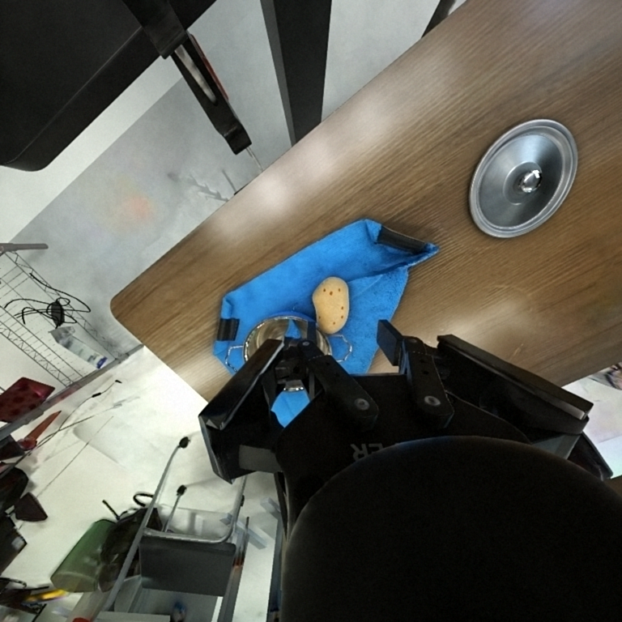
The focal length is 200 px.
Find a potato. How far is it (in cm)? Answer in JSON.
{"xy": [325, 305], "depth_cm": 19.6}
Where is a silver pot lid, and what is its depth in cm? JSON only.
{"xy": [526, 193], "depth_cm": 19.5}
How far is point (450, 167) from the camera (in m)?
0.191
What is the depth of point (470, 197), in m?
0.196
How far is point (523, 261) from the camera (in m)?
0.222
